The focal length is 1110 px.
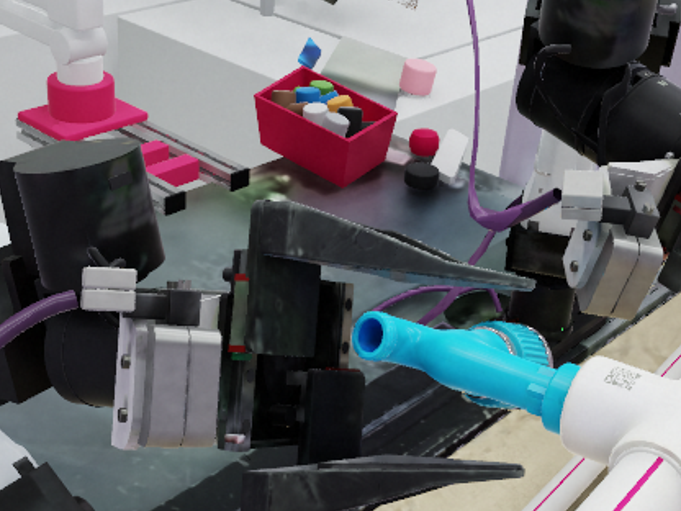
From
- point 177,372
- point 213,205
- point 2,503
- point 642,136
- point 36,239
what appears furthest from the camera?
point 213,205

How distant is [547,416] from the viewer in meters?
0.414

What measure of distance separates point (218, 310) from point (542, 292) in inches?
26.98

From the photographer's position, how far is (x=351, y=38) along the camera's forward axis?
78.84 inches

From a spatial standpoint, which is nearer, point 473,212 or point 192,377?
point 192,377

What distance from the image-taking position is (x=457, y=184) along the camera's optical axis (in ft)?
4.794

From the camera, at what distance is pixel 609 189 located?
1.640 feet

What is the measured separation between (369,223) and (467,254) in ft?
0.428

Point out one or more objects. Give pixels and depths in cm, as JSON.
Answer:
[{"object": "pink cylinder", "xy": [421, 76], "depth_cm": 176.0}, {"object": "short black cylinder", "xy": [419, 176], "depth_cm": 142.7}, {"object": "red box", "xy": [369, 146], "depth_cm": 144.1}, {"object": "blue water faucet", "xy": [506, 367], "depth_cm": 43.0}, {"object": "long white block", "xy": [449, 164], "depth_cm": 148.2}]

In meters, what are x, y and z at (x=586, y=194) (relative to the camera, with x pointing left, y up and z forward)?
(-0.107, 0.027, 0.481)

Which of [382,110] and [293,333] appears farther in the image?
[382,110]

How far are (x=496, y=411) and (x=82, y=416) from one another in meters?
0.375

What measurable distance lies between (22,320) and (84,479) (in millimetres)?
571

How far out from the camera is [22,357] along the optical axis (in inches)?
20.70

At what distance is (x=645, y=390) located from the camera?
39.2 cm

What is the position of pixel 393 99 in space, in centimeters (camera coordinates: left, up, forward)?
(-8.4, 24.5, 174.7)

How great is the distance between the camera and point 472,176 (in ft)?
1.707

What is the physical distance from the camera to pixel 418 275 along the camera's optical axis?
18.48 inches
